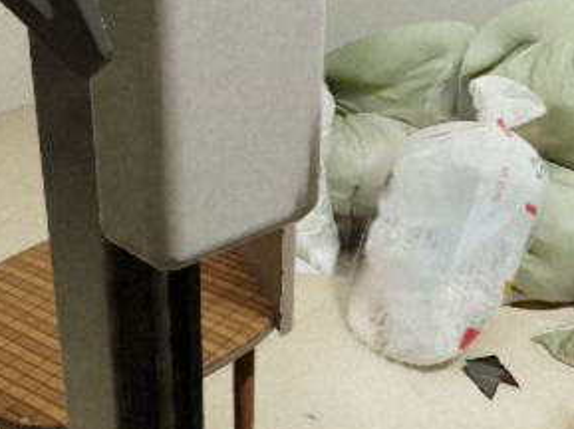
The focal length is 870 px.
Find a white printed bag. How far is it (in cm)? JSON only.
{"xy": [439, 179], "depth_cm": 190.7}
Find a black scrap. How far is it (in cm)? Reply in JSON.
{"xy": [493, 366], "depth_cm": 188.1}
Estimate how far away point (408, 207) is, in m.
1.932
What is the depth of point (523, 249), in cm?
189.6
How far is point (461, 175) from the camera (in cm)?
188.8
